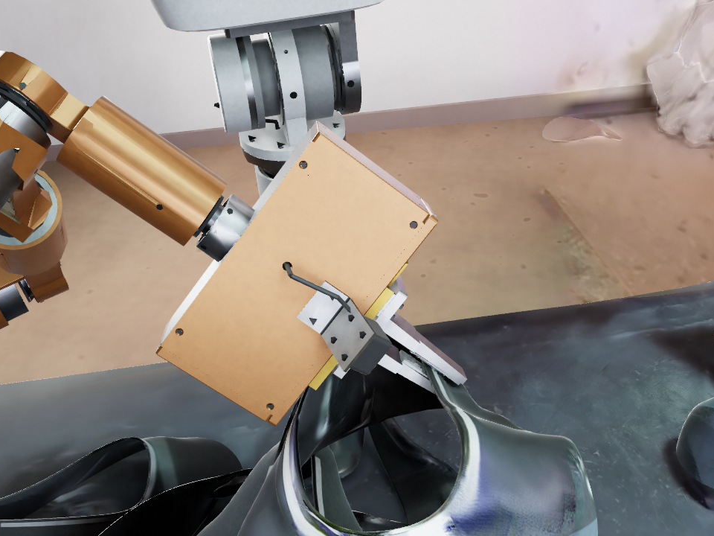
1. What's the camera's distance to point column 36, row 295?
71.8 centimetres.
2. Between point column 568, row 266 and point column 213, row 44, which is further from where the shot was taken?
Point column 568, row 266.
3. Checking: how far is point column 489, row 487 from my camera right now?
41.0 centimetres.
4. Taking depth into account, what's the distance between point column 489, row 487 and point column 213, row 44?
61.5 centimetres.
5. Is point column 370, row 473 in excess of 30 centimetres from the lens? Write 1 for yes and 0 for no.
1
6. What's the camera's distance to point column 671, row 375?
85.8 centimetres.
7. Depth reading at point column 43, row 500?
76.3 centimetres.
